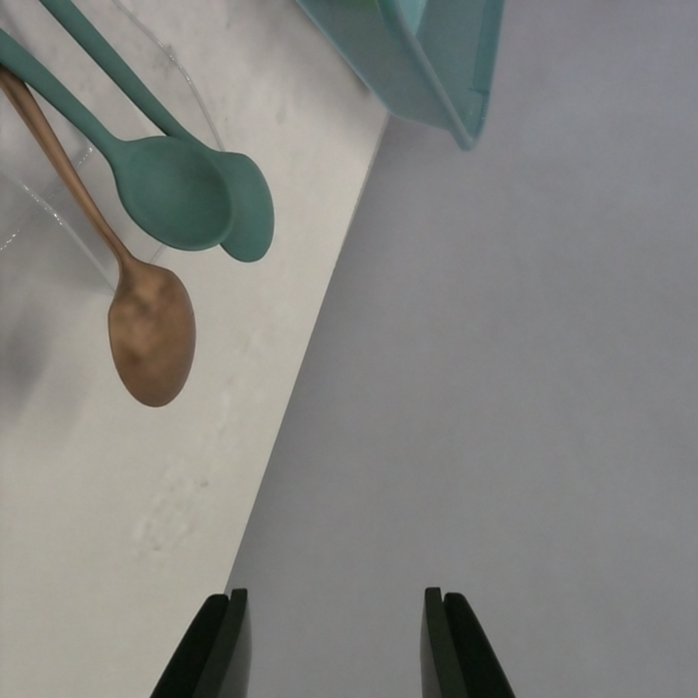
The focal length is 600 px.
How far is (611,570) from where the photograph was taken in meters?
0.411

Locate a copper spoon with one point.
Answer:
(146, 357)

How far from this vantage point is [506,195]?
0.584m

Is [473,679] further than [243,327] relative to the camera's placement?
No

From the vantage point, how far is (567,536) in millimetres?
427

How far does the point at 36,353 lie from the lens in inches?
10.01

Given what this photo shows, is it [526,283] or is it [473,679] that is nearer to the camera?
[473,679]

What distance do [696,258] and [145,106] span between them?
462 mm

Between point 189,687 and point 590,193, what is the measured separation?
56.8 cm

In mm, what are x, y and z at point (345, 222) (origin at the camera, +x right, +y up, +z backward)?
(-3, 115, -547)

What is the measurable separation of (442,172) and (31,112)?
1.593 feet

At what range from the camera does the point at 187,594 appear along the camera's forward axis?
39.9cm

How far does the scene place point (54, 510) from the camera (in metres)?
0.278

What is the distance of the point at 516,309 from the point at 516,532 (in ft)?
0.617

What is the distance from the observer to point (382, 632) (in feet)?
1.406

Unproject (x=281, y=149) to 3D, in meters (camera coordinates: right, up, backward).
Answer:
(-0.046, 0.138, -0.418)

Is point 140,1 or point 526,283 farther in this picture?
point 526,283

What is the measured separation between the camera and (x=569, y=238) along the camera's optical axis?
21.42 inches

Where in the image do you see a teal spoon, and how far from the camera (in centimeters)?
[168,169], 22.2 centimeters
